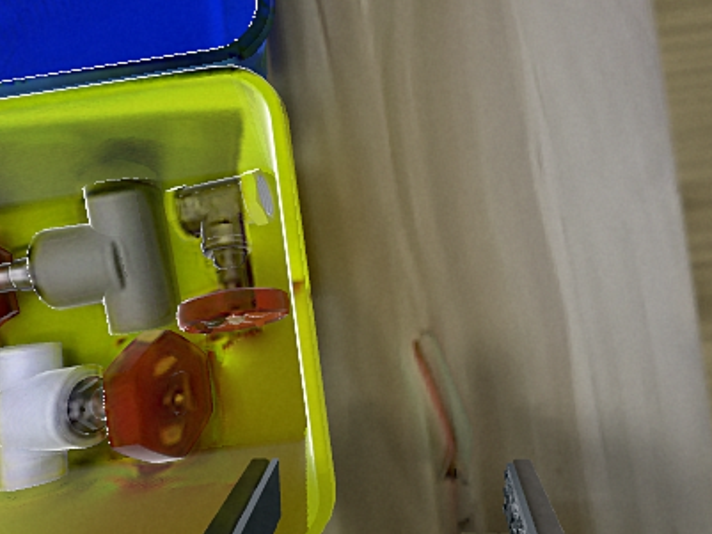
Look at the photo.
To aim at the brass valve at (228,247), where should the TCP go, across and up or down?
80mm left, then 68mm up
Quick one: gripper-relative move to the point at (265,114), all three components?
51mm left, then 124mm up, then 54mm forward
Would moving the gripper 40mm in its pointing direction leave it still before the white stop valve at (29,435)? Reply YES or NO.
YES
how much to nudge the hand left or right for the white stop valve at (29,435)
164mm left
Along the gripper's pointing direction, how far is the fingertip plane from the brass valve at (228,247)?
83mm
